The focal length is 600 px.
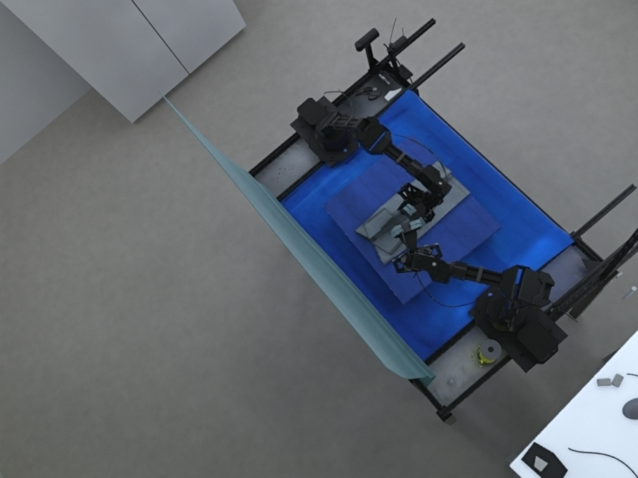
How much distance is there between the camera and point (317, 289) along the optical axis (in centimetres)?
301.1

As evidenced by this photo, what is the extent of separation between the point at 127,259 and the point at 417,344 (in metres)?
1.89

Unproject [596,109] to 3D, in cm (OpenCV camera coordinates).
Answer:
(136.7, -64.0, 295.8)

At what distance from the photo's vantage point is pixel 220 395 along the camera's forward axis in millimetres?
2961

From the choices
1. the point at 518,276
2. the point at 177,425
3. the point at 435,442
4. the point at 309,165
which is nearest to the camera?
the point at 518,276

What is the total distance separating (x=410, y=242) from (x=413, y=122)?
72.3 centimetres

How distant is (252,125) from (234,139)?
0.420 feet

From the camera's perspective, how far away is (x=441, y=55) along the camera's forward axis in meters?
3.25

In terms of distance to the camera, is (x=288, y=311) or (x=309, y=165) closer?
(x=309, y=165)

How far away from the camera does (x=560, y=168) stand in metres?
2.91

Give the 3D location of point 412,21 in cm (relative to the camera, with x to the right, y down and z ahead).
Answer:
(52.2, -122.0, 336.4)

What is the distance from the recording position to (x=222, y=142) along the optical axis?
3415mm

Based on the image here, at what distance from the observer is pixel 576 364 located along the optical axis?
2626 mm

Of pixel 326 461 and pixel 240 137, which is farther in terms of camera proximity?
pixel 240 137

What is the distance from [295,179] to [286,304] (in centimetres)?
84.0

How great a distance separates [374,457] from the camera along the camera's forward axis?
2.70 meters

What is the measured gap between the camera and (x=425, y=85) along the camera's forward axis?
3.22m
